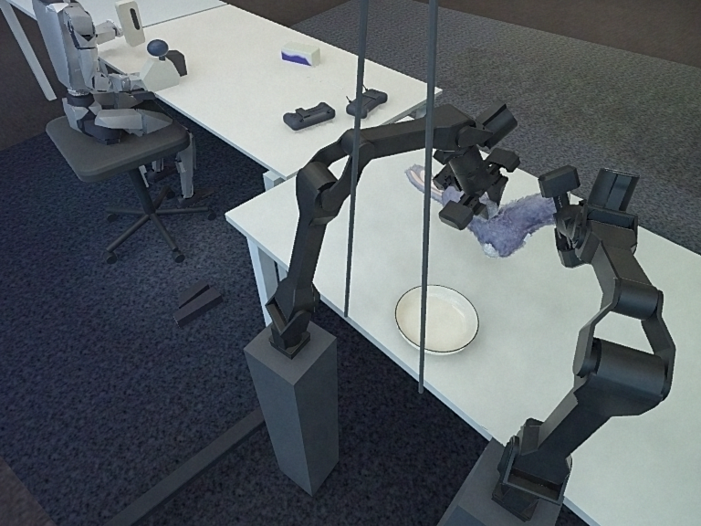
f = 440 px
Prompt: Looking at this photo, what's the depth of the surface at 585,445?
Options: 3.39 m | 0.80 m | 0.39 m | 1.64 m
Response: 0.80 m

Prompt: I need to know which is nearer the camera, the dark controller at pixel 321,110 or the surface at 643,223.
Options: the dark controller at pixel 321,110 | the surface at 643,223
Response: the dark controller at pixel 321,110

Prompt: How long would a straight line from the surface at 121,68 to the surface at 120,98 be?
Options: 0.21 m | 0.32 m | 0.14 m
Response: 0.14 m

Prompt: How far apart, point to point, are the surface at 290,412 and the dark controller at pixel 321,110?
Options: 0.54 m | 0.29 m | 1.01 m | 1.91 m
Response: 1.01 m

